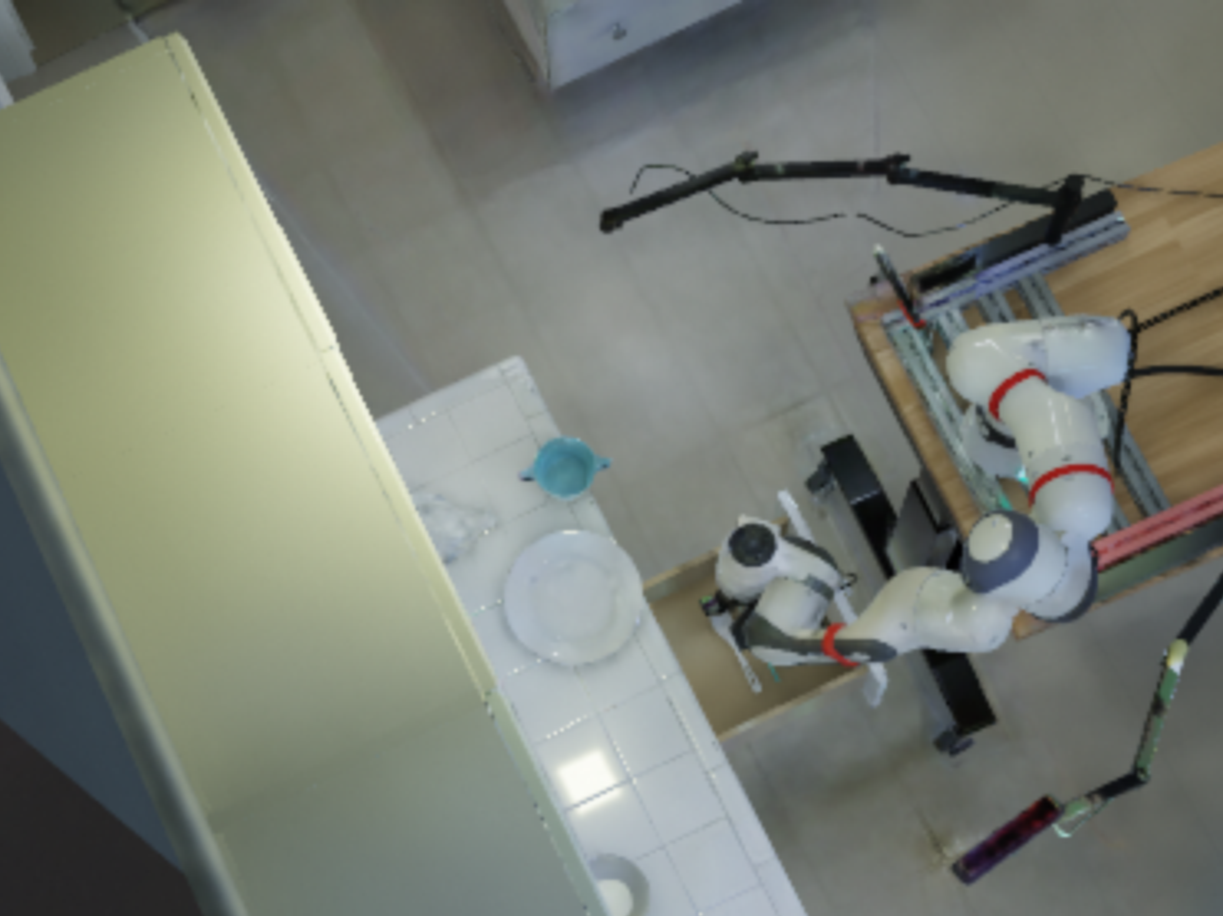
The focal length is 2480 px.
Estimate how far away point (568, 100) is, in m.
5.060
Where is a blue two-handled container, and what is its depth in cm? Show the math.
Pixel: (555, 472)
Edge pixels: (537, 451), (591, 484)
Apparent size = √((591 - 537)² + (484 - 451)²) = 63 px
Real size ≈ 10.1 cm
Depth = focal length · real size / apparent size = 2480 · 10.1 / 63 = 397.6 cm
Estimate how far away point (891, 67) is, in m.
5.025
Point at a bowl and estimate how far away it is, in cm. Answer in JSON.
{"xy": [608, 861], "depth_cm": 363.7}
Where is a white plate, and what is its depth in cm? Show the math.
Pixel: (555, 601)
Edge pixels: (504, 598), (641, 598)
Apparent size = 641 - 504 = 137 px
Real size ≈ 20.9 cm
Depth = focal length · real size / apparent size = 2480 · 20.9 / 137 = 378.3 cm
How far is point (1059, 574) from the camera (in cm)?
331.8
